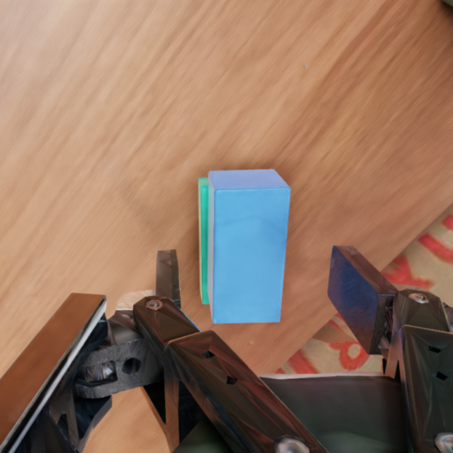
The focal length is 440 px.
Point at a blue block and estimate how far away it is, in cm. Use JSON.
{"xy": [253, 291], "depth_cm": 18.3}
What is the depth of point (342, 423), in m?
0.08
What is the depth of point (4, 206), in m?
0.22
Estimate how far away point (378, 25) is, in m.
0.19
